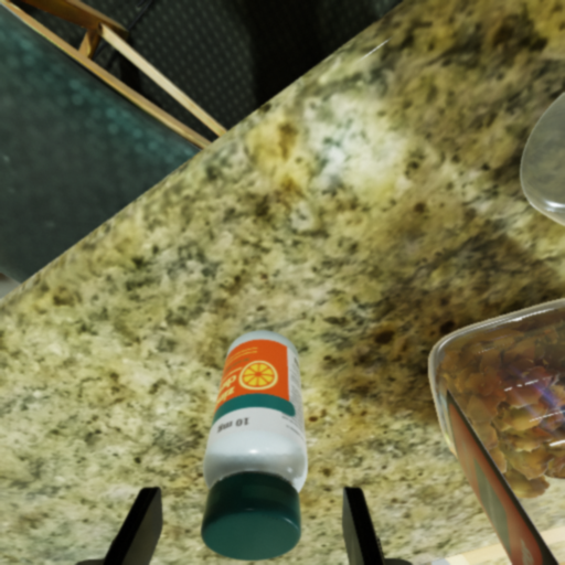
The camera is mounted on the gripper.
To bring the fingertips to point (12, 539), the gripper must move twenty-eight centimetres left, twenty-one centimetres down and seventeen centimetres forward.
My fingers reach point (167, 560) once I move twelve centimetres left, twenty-six centimetres down and eighteen centimetres forward.
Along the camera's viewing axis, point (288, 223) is seventeen centimetres out.
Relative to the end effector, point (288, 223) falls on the right.
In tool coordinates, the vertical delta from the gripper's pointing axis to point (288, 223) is twelve centimetres up.
